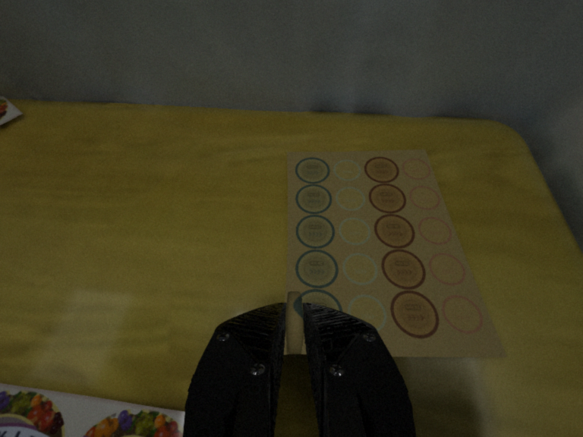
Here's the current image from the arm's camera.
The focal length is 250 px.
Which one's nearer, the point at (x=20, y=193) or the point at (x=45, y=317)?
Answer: The point at (x=45, y=317).
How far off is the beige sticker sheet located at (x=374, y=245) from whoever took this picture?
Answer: ~17.5 centimetres.
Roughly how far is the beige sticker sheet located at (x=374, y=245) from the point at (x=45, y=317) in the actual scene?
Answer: ~21.8 centimetres.
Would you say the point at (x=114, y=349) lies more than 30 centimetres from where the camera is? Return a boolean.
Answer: False
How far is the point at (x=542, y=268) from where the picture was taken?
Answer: ~16.5 centimetres.
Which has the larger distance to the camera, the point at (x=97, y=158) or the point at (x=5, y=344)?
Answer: The point at (x=97, y=158).
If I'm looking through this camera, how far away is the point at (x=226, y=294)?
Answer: ~16.3 centimetres.
